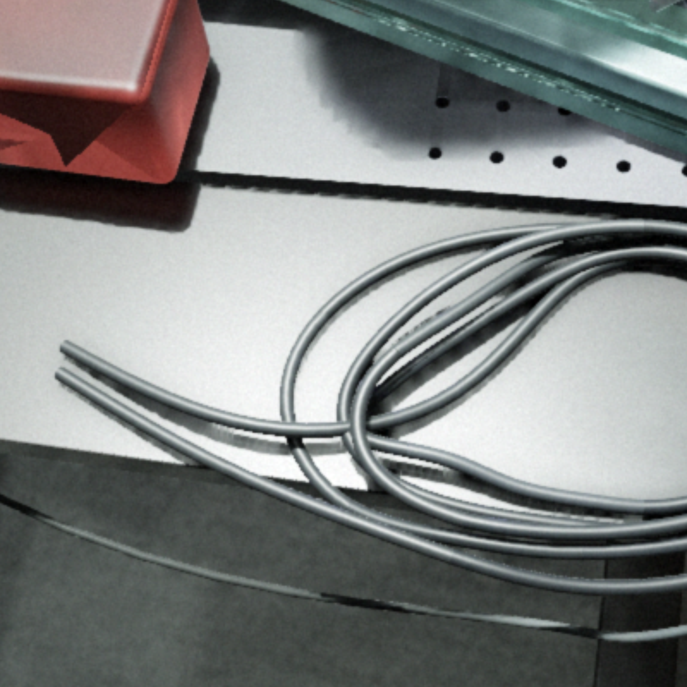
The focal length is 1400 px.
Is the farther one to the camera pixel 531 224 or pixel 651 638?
pixel 531 224

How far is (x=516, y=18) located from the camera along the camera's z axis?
564mm

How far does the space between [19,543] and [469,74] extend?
104.0 centimetres

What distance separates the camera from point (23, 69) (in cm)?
54.1

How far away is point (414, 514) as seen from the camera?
4.827 feet

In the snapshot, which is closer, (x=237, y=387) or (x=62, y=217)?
(x=237, y=387)

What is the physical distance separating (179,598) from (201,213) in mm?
926

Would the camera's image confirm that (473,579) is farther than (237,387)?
Yes

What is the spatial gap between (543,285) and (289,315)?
0.336 feet

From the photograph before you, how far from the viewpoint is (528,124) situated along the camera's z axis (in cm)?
58.9

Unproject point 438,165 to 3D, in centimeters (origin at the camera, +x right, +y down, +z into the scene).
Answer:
(3.9, -7.4, 58.4)

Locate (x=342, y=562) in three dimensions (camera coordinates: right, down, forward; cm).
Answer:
(-0.1, 22.8, 145.7)

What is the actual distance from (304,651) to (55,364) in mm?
906

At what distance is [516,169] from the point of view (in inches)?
22.85

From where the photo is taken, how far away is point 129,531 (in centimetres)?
149.3

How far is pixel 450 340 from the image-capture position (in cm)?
55.0

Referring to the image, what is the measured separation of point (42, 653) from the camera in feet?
4.749

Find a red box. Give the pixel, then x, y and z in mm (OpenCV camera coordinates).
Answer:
(35, 33), at (-122, -123, 548)
